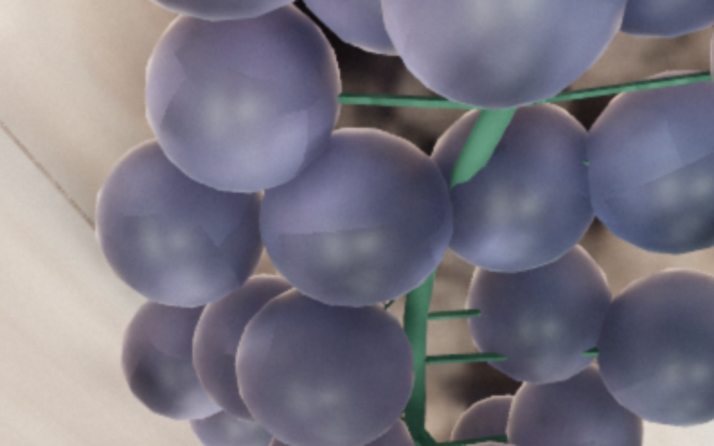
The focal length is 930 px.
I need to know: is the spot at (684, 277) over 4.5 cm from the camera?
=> Yes
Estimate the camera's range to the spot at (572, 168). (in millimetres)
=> 80
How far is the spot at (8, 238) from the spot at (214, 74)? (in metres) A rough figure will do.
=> 0.06
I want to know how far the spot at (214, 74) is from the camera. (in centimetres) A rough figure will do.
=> 7
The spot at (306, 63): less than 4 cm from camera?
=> No
